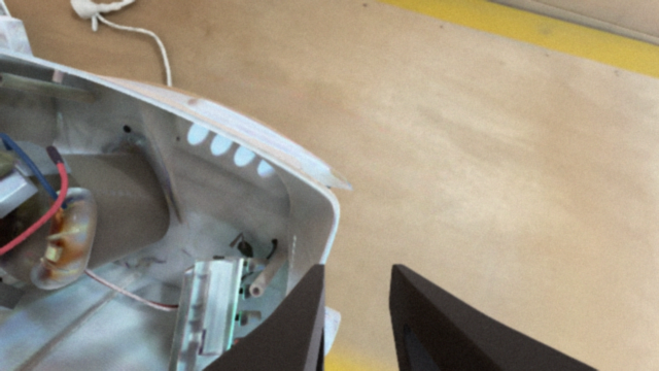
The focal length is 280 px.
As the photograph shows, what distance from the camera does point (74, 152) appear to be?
22.4cm

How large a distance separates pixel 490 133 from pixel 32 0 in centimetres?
51.7

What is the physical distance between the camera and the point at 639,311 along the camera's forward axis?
233 millimetres

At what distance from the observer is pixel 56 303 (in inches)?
7.32

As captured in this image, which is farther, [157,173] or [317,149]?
[317,149]

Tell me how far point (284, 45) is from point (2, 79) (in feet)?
0.726

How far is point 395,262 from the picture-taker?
0.242 m

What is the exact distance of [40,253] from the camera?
0.156 m

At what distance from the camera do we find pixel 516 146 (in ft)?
0.900

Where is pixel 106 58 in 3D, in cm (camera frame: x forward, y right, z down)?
(29.7, -23.4, -13.3)

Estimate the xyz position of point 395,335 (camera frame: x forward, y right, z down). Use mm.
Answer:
(72, 17, 38)

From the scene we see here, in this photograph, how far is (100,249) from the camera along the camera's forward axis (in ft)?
0.517

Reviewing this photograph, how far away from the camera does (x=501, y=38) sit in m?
0.312

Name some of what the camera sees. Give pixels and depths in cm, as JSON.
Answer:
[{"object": "red wire", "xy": [58, 158], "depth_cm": 11.5}, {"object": "white power cord", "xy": [87, 9], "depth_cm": 29.8}]

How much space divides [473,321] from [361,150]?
0.772ft

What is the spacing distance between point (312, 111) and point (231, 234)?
0.484ft

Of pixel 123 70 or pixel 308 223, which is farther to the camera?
pixel 123 70
